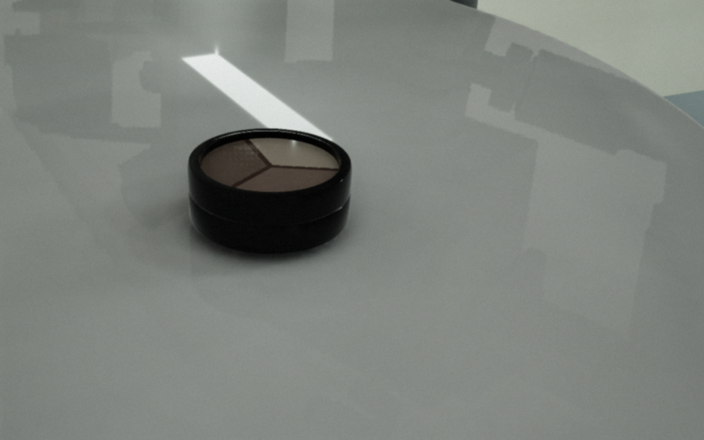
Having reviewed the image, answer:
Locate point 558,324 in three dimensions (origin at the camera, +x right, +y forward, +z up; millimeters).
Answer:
(56, 262, -28)

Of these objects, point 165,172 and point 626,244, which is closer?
point 626,244

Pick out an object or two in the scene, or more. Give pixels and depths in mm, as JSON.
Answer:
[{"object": "round makeup pot", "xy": [282, 166], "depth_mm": 296}]

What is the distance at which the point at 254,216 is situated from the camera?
0.906 feet

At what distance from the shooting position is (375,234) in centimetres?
30.1

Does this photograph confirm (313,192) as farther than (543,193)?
No

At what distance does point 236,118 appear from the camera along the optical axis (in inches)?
14.78

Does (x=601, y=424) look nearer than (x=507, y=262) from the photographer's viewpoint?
Yes

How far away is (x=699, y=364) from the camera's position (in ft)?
0.82

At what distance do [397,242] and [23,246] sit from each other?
0.11 metres

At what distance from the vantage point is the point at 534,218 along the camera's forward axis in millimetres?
315

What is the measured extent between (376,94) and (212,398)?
205mm

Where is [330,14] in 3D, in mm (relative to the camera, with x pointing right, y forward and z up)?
(-11, 501, 106)

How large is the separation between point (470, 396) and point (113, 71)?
245mm

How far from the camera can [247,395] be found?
230mm

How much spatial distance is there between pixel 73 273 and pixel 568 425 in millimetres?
140

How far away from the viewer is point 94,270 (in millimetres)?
275

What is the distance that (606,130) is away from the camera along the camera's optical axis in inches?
15.10
